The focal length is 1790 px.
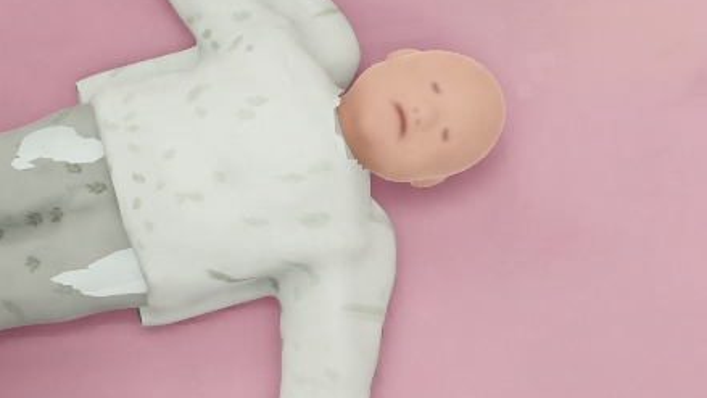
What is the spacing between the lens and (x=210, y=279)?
1.337 m

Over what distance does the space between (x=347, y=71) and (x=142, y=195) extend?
0.650ft

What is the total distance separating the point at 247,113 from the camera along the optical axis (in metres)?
1.330

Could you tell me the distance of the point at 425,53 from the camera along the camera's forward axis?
138.5 centimetres

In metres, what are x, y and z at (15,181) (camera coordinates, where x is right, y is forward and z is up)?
(-0.244, 1.319, 0.013)

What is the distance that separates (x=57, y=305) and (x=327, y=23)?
0.299 meters

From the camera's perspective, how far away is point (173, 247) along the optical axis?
1.319 m

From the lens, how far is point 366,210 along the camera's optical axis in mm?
1376

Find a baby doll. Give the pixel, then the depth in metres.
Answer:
(392, 107), 1.346 metres

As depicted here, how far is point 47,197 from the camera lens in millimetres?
1321

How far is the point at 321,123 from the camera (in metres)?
1.345

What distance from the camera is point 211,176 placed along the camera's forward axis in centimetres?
132.1

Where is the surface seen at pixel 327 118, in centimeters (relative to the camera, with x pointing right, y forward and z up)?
(-1.9, 134.8, 6.0)
